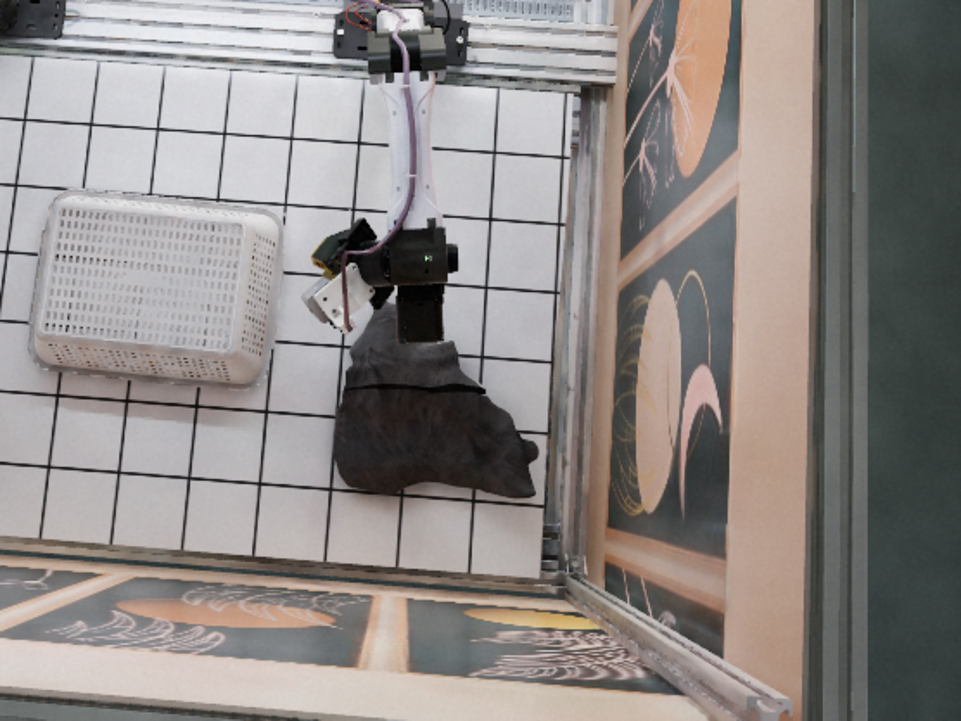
Looking at the white plastic basket at [234, 372], how wide is it?
Answer:
0.36 m
Estimate depth: the white plastic basket at [234, 372].
Answer:
1.77 m
